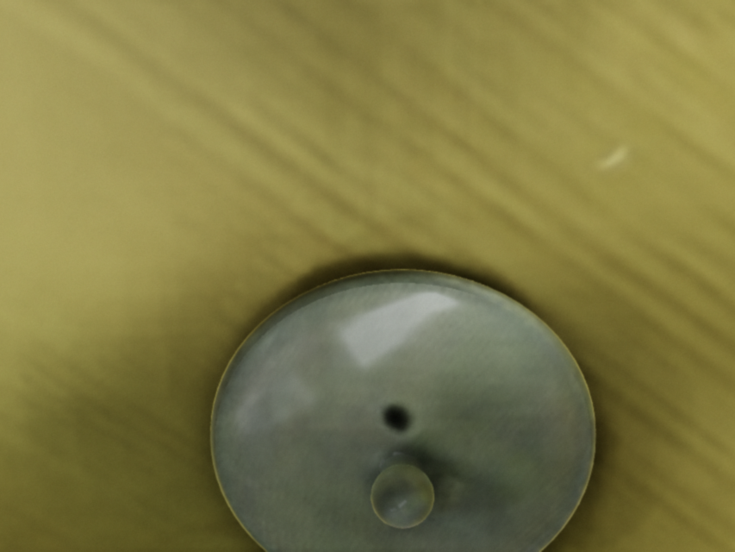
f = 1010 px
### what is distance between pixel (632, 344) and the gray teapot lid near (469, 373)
Just about 1.2 inches.

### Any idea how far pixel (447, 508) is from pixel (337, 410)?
About 0.9 inches.

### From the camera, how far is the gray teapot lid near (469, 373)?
Close to 5.3 inches.

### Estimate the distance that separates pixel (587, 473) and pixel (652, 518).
approx 1.0 inches

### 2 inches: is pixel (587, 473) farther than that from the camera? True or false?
true

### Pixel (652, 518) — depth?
Estimated at 6.4 inches.

